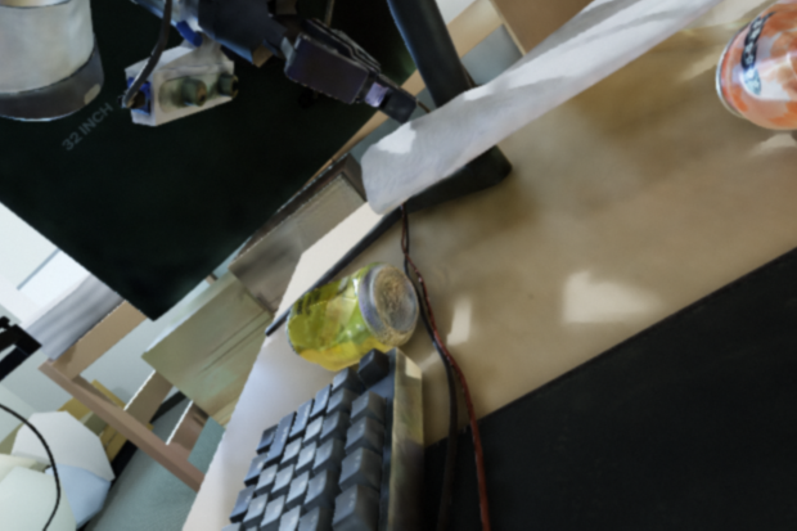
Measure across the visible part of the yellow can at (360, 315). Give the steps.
True size ~ 12.1 cm
Opposite edges: (290, 346), (415, 291)
Size in the image = sqrt((415 - 290)**2 + (346 - 291)**2) = 137 px
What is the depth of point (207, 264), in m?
0.549
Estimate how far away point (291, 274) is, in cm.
162.2
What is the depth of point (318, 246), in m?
0.868
